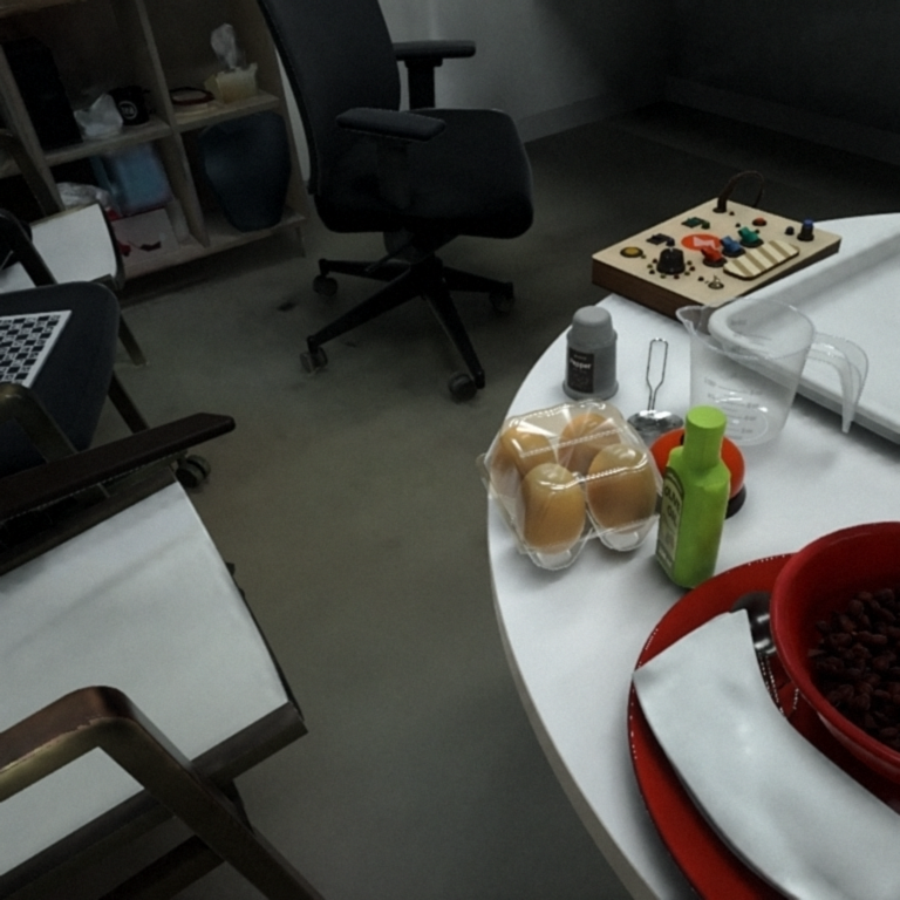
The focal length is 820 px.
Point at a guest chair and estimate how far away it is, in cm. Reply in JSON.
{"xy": [134, 738], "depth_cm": 62.5}
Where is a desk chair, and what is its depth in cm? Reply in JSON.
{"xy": [380, 156], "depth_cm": 174.9}
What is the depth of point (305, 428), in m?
1.921
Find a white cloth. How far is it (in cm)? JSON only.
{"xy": [802, 858], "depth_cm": 34.4}
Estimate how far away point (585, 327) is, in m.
0.630
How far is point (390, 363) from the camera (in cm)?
210.9
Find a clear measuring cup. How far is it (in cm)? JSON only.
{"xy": [731, 335], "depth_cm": 62.3}
